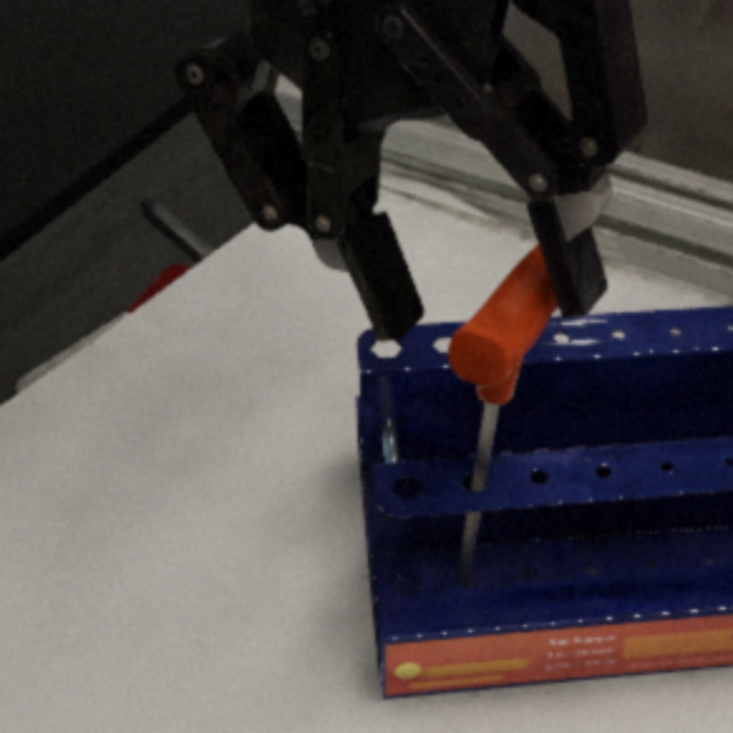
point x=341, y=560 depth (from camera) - 20 in
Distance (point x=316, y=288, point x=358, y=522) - 6 in
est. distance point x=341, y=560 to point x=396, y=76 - 8 in
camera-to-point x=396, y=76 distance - 15 in
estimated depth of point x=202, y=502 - 21 in
